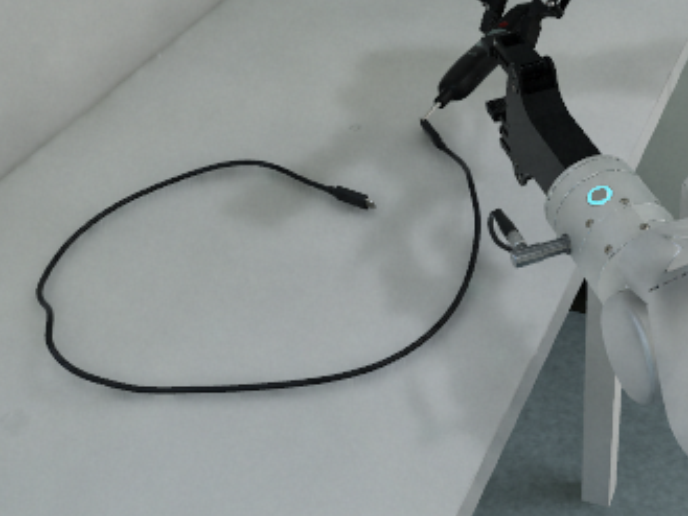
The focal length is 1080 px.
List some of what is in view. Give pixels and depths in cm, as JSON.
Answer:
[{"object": "black data cable", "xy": [339, 193], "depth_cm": 82.8}]

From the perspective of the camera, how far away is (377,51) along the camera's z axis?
40.65 inches

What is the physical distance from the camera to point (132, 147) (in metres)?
0.938

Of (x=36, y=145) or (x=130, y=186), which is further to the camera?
(x=36, y=145)

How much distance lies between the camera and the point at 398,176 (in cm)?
85.6

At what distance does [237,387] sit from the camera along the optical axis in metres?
0.680

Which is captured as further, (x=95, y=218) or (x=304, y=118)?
(x=304, y=118)

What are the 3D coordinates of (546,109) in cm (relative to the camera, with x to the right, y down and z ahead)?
(12.4, -9.1, 65.1)

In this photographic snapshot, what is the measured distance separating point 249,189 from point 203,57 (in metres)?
0.248

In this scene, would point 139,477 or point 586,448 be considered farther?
point 586,448

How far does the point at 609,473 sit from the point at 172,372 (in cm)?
89.5

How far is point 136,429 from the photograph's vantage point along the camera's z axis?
668 mm

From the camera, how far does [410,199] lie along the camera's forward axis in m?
0.829

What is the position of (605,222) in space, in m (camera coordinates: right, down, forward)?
(0.139, -0.019, 0.563)

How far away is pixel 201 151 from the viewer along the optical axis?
36.22 inches

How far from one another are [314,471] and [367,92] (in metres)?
0.441

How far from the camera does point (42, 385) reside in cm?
71.0

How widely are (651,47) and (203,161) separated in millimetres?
425
